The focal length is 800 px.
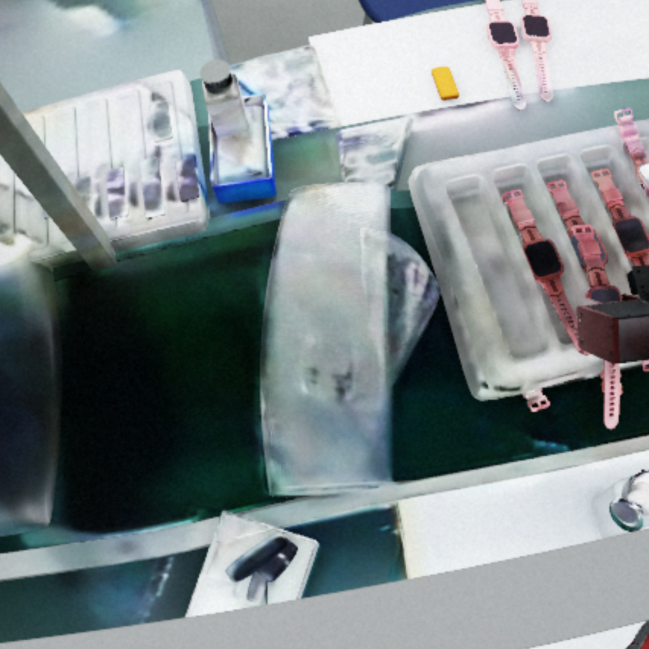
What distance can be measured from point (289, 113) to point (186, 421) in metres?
0.456

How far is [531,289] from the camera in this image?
915 mm

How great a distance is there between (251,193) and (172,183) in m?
0.106

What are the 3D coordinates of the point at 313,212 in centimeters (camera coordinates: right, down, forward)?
(-1.3, -14.6, 103.1)

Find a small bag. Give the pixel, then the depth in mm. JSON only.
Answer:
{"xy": [373, 142], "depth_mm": 1063}

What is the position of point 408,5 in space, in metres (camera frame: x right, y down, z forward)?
(0.180, -0.663, 1.570)

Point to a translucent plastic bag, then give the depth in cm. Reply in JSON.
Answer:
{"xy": [341, 440], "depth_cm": 90.6}

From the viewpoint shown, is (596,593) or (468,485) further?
(468,485)

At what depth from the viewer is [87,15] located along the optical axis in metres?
1.365

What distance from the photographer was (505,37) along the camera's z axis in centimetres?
111.2

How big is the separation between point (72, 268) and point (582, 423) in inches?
26.75

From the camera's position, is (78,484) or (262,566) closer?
(262,566)

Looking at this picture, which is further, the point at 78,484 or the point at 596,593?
the point at 78,484

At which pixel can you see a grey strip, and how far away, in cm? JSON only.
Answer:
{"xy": [149, 544], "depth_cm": 88.2}

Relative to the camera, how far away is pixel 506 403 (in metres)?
0.921

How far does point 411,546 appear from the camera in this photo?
87.5 centimetres

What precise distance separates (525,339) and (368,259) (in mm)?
218

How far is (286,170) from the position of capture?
1.072m

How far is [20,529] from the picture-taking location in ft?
2.956

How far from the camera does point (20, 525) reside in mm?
900
